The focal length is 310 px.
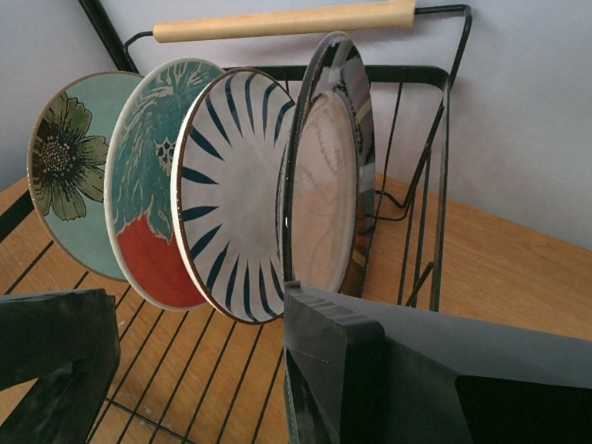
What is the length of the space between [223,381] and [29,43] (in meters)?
0.673

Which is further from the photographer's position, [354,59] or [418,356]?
[354,59]

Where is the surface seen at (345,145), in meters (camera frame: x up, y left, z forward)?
(0.068, -0.042, 0.284)

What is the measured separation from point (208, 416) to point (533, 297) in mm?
303

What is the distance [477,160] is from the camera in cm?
33.1

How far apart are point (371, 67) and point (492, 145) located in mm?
134

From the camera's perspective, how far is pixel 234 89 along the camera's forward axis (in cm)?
23.2

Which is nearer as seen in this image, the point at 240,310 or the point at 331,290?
the point at 240,310

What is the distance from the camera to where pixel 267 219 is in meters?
0.277

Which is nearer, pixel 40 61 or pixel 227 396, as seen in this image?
pixel 227 396

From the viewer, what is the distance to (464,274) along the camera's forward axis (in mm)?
321

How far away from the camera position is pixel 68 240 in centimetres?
23.0

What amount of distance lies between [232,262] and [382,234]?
0.629 feet

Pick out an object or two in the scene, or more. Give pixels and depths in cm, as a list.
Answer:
- black wire dish rack (248,24): 28.0 cm

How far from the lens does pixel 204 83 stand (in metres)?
0.259

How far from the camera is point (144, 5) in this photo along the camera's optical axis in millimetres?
483

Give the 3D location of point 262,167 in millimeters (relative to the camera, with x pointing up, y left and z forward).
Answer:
(47, 31, 269)

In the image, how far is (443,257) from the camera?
0.334 m
